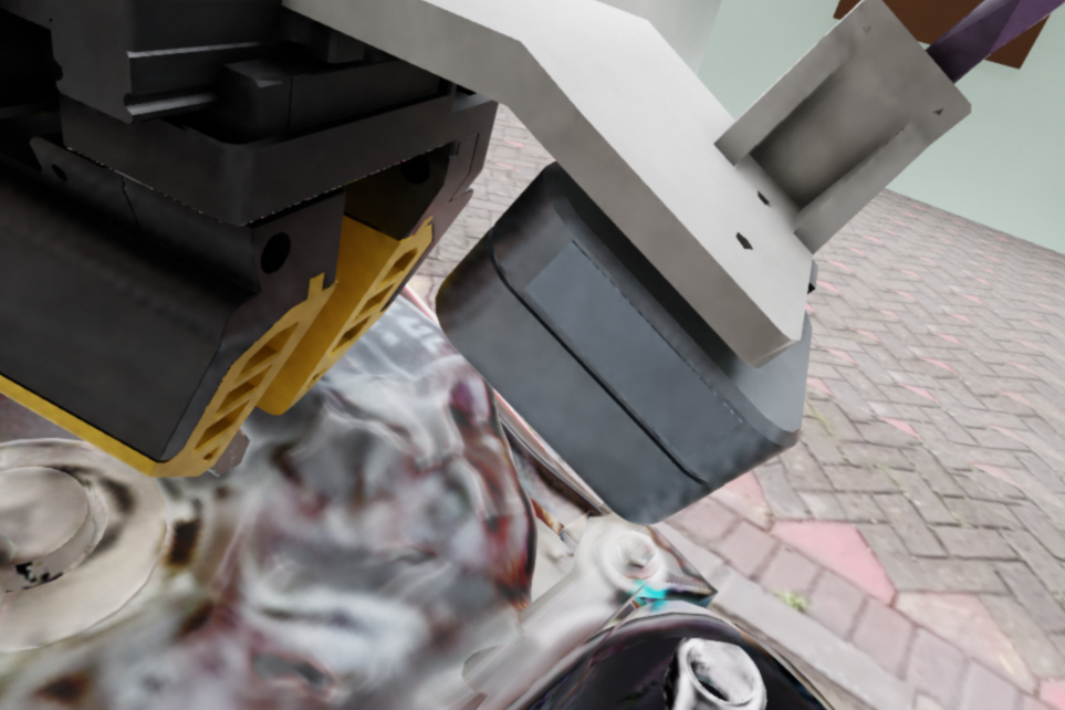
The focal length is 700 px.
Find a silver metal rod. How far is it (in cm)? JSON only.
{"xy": [733, 677], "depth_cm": 18.4}
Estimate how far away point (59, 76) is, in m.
0.074
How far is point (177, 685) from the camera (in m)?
0.119
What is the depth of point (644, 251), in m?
0.069
